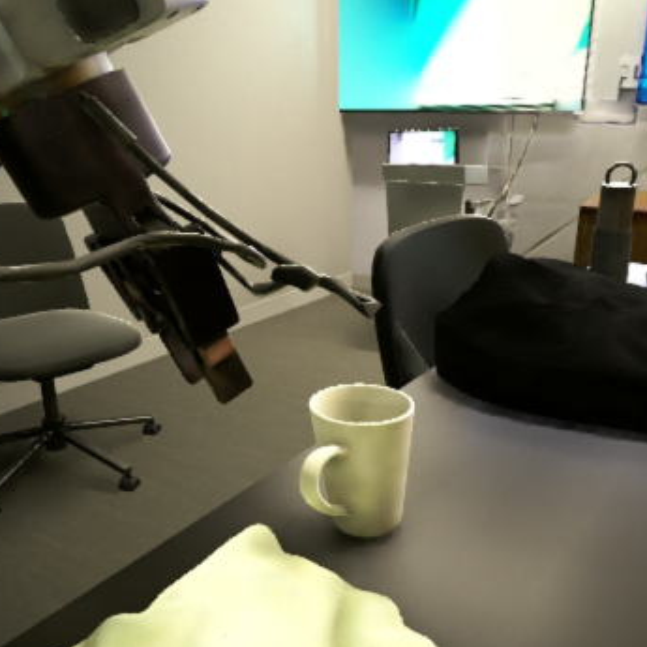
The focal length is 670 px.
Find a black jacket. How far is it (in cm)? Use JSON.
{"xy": [526, 317], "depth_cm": 86.2}
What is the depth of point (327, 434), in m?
0.52
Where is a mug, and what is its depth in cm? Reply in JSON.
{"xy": [372, 436], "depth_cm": 51.3}
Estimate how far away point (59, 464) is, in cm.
211.9
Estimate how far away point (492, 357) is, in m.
0.81
